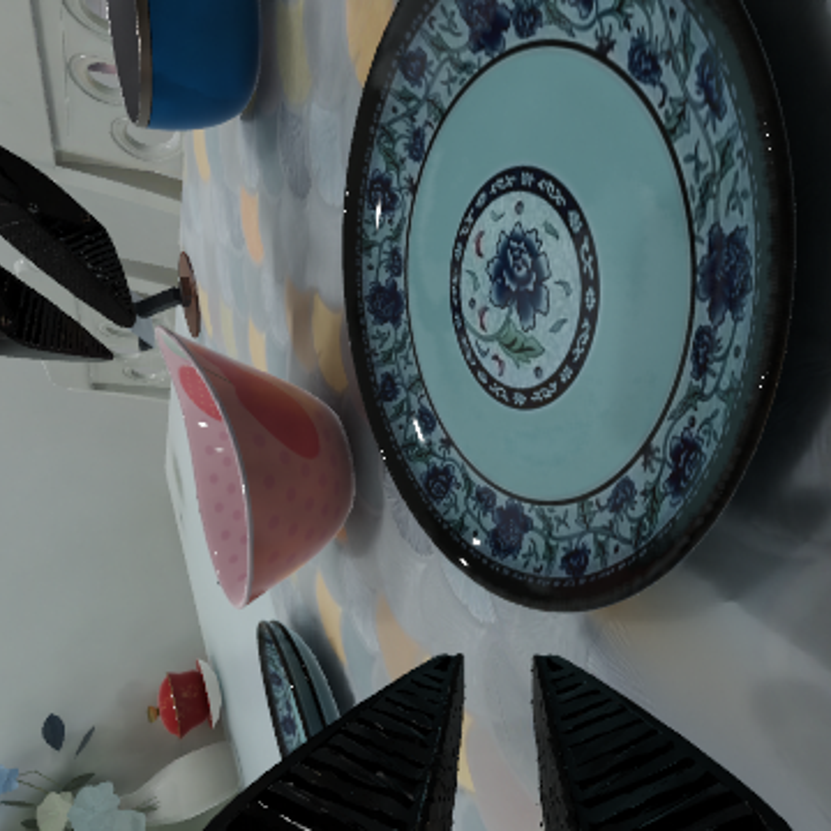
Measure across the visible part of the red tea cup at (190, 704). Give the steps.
True span ~ 8.6 cm
Edges: (185, 672), (194, 726)
Apparent span = sqrt((194 - 185)**2 + (726 - 672)**2) = 55 px
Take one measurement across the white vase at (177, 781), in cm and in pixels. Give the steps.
True span ~ 8.5 cm
Edges: (169, 764), (194, 814)
Apparent span = sqrt((194 - 169)**2 + (814 - 764)**2) = 56 px
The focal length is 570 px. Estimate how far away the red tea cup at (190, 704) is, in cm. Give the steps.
Distance = focal length * true span / apparent span = 570 * 8.6 / 55 = 89.1 cm
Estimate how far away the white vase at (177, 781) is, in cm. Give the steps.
Distance = focal length * true span / apparent span = 570 * 8.5 / 56 = 86.5 cm
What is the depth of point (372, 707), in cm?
8.9
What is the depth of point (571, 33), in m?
0.133
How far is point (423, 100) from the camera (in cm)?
18.3
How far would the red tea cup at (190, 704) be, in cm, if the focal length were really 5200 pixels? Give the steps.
Distance = focal length * true span / apparent span = 5200 * 8.6 / 55 = 813.1 cm
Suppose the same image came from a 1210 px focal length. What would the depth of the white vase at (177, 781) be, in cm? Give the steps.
Distance = focal length * true span / apparent span = 1210 * 8.5 / 56 = 183.7 cm
